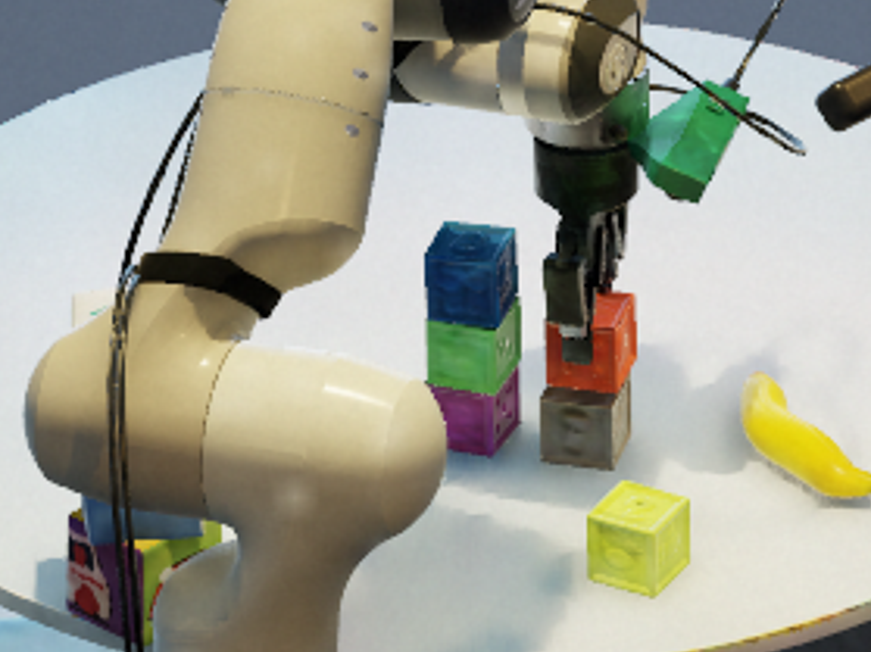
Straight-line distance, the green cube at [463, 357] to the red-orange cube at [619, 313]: 0.4 ft.
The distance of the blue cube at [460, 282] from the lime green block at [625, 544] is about 0.8 ft.
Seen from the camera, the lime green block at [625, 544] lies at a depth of 12.8 ft.
